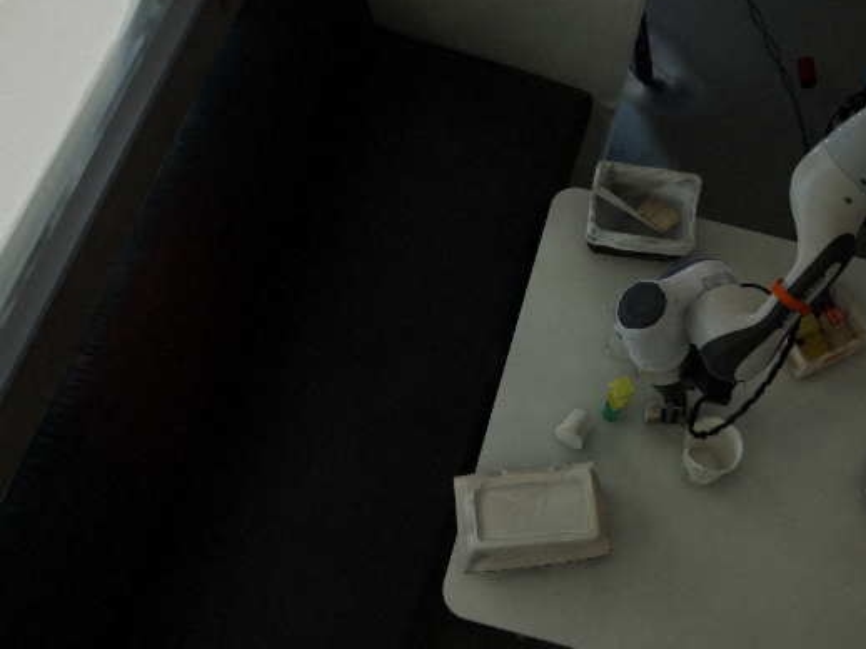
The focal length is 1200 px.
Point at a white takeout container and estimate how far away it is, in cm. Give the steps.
Position in the image: (551, 509)
Edge pixels: (457, 524), (605, 506)
Span in the image = √((605 - 457)² + (524 - 506)²) = 149 px
Real span ≈ 22.3 cm
Depth = focal length × real span / span in the image = 1200 × 22.3 / 149 = 179.6 cm
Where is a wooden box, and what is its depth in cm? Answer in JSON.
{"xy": [851, 337], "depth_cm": 199.5}
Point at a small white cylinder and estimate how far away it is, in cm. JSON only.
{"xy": [576, 422], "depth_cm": 186.8}
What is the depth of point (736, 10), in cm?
315.6
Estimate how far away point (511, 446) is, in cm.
189.1
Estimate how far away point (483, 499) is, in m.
1.78
